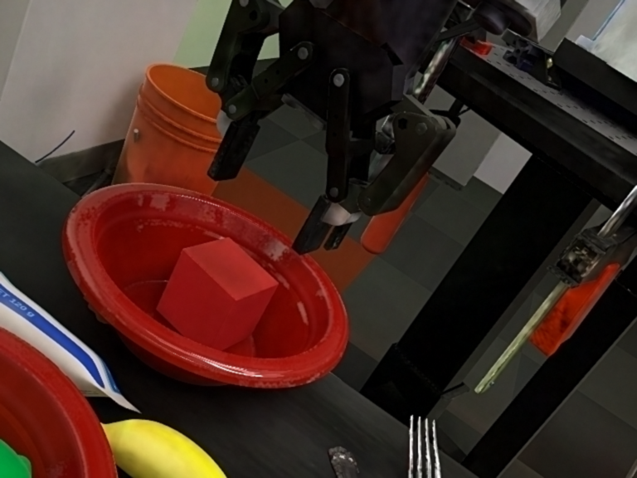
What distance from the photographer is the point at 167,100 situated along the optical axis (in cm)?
174.0

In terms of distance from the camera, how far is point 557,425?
2.092m

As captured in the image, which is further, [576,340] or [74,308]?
[576,340]

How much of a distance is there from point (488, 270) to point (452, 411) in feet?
4.279

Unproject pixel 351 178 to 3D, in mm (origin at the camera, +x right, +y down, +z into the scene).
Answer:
(18, -32, 380)

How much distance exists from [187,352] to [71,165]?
1.672 metres

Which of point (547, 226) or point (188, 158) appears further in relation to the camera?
point (188, 158)

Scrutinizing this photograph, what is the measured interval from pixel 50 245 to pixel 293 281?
0.156 m

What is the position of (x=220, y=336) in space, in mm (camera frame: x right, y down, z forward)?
(-58, 57, 415)

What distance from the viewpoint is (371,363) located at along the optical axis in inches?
74.43

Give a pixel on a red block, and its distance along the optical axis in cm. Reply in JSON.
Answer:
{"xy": [198, 295], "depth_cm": 41.4}

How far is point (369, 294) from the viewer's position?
2207 mm

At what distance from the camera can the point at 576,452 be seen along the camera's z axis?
201.2cm

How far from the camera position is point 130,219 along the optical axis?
0.440m

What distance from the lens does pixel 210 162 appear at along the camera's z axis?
1.838 m

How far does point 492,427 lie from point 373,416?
109.6 centimetres

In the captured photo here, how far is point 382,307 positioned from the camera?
85.69 inches

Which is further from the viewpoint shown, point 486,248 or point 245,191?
point 245,191
